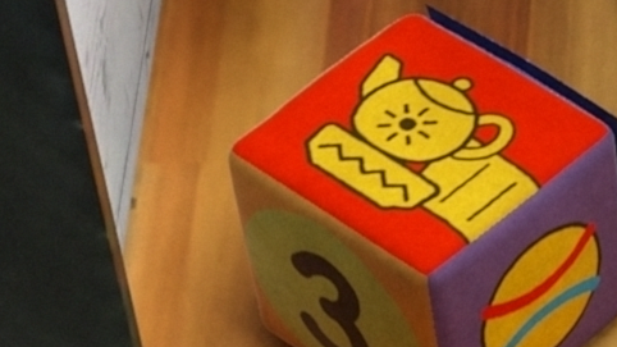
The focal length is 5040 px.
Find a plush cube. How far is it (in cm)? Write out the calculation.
Pixel: (515, 228)
Edge pixels: (287, 341), (590, 100)
Size in the image = sqrt((590 - 287)^2 + (341 - 100)^2) = 387 px
Actual size ≈ 10.8 cm
Depth = focal length * actual size / size in the image = 5040 * 10.8 / 387 = 140.7 cm
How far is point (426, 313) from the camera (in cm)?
132.1
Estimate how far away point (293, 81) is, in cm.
148.2
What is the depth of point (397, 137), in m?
1.344
